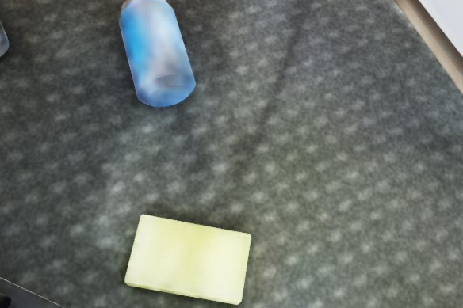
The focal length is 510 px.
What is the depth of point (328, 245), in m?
0.543
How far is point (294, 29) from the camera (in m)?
0.658
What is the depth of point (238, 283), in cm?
49.3
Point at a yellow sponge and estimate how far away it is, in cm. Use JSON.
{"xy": [185, 251], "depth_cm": 50.0}
